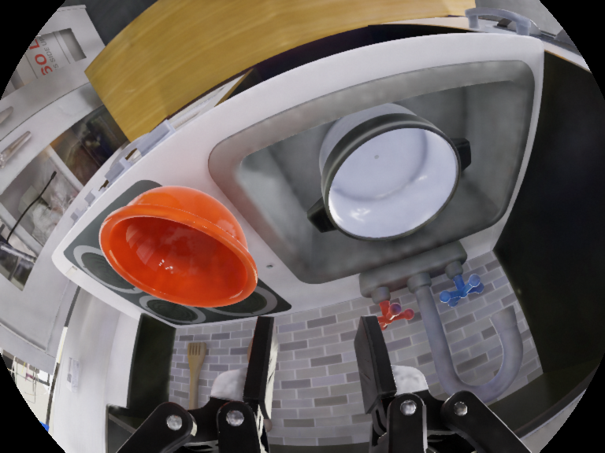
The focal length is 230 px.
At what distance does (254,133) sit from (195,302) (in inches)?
5.28

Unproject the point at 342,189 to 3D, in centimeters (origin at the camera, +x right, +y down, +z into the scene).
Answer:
(4.3, -4.0, 24.0)

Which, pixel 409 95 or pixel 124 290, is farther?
pixel 124 290

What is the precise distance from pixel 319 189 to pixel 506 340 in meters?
0.230

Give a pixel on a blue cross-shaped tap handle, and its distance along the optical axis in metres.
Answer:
(463, 288), 0.186 metres

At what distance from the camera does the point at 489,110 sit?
0.442 ft

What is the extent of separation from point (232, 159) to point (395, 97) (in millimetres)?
101

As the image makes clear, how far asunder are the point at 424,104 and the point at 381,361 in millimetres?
211

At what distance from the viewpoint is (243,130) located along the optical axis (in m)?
0.115

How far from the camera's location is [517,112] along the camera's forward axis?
10.3 cm

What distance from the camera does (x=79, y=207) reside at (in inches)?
17.03

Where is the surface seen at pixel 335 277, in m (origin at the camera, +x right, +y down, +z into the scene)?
(0.036, 0.056, 0.242)

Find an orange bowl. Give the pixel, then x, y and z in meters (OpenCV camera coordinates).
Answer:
(174, 261), at (-0.107, 0.029, 0.167)

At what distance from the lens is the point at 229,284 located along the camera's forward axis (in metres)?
0.162

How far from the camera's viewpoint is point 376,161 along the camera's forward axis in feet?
0.705

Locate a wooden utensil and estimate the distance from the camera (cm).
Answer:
(198, 355), 31.7 cm

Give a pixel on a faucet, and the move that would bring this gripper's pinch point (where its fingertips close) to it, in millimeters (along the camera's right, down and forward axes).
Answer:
[436, 338], offset (121, 62, 79)

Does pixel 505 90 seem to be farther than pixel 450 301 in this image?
No

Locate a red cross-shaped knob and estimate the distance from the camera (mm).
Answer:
(395, 310), 188 mm

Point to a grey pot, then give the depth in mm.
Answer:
[400, 180], 234 mm

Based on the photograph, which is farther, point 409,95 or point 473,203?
point 473,203

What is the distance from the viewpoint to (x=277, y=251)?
0.199 m

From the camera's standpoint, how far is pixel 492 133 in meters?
0.145
